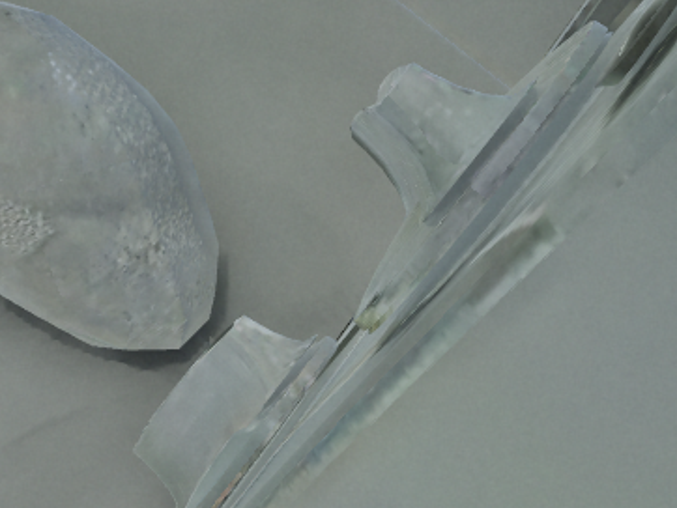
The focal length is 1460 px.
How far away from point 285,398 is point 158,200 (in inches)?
2.66

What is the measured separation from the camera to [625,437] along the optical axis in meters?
0.125

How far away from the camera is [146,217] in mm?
253

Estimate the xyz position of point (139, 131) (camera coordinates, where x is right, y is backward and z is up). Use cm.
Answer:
(-3.4, -24.9, 2.1)

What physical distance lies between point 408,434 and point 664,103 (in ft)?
0.165

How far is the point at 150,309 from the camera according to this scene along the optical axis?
0.262 metres

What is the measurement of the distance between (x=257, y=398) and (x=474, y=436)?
0.071m

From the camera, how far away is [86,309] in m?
0.255

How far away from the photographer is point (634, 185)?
10.6cm

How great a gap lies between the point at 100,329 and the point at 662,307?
163 millimetres

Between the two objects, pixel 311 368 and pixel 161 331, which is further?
pixel 161 331

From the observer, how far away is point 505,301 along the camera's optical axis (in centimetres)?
12.1

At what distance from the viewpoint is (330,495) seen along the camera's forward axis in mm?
155

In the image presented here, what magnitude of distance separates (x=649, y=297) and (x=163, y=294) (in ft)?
0.524

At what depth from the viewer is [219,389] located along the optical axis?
0.208 metres

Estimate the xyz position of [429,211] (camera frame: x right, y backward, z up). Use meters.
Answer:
(0.008, -0.137, 0.004)

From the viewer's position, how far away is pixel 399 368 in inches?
5.33

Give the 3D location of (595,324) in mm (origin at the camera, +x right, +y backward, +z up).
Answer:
(21, -118, -6)
